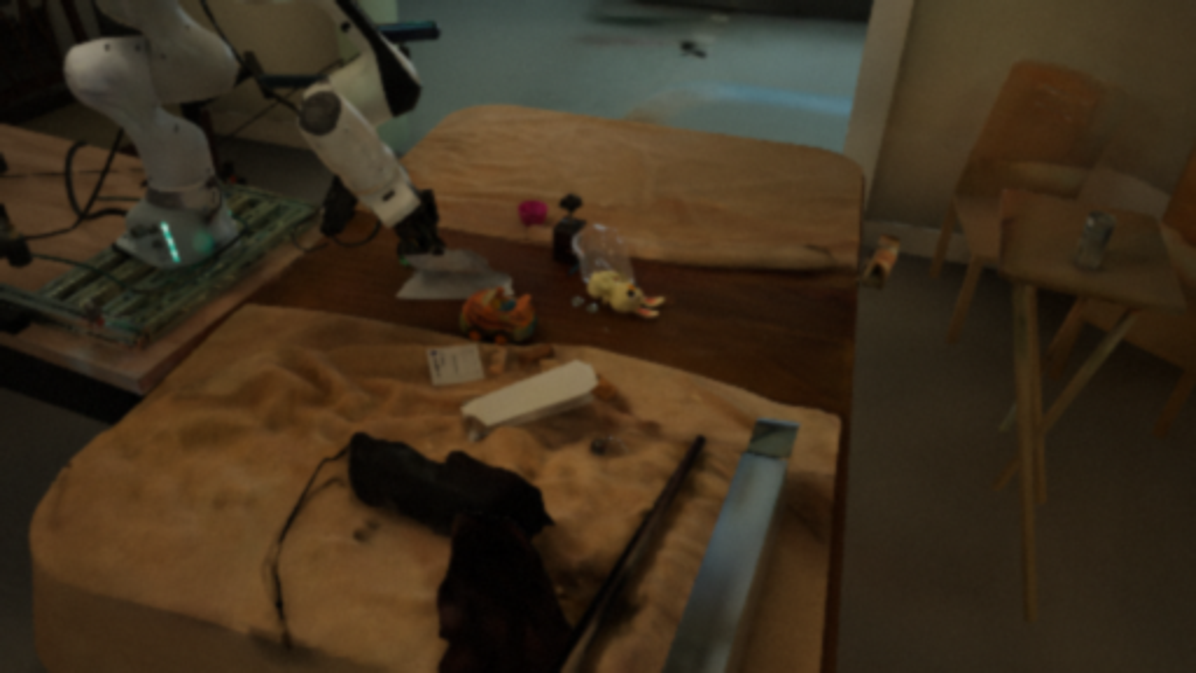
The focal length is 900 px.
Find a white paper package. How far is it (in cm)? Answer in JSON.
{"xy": [487, 412], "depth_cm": 124.8}
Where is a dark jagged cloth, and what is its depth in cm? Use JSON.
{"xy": [505, 604], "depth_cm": 99.1}
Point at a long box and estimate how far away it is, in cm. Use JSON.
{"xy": [739, 543], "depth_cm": 103.0}
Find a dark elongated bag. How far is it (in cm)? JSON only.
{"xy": [437, 501], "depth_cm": 111.3}
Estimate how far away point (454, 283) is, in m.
1.595
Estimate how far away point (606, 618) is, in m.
1.011
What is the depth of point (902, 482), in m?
2.281
